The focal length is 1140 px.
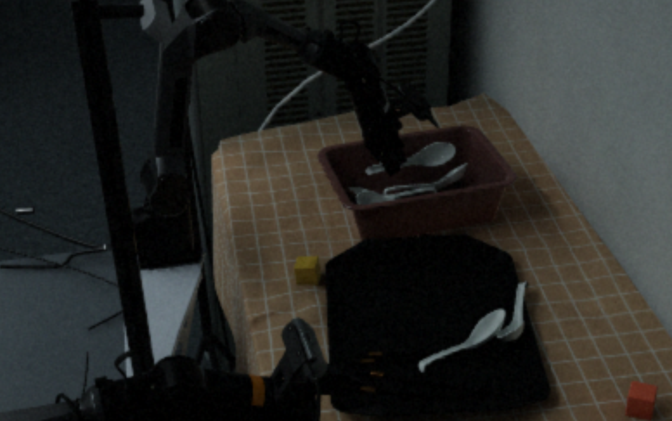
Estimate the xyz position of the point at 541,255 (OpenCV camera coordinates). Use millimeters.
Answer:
(333, 73, 1840)

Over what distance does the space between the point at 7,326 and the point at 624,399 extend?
0.906 meters

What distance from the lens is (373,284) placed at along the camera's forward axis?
1785mm

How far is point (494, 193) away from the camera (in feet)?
6.191

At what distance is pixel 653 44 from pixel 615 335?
0.423 m

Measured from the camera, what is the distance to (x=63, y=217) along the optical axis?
3464mm

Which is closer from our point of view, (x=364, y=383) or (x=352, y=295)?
(x=364, y=383)

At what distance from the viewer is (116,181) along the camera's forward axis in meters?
1.429

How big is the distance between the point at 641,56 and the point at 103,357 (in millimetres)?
890

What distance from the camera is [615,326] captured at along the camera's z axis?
1.676 meters

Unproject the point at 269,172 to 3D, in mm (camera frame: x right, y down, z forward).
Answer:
(-123, -70, 2117)

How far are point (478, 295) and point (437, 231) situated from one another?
0.638ft

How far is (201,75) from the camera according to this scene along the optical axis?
2397 mm

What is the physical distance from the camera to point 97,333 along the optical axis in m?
1.699

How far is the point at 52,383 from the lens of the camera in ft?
5.259
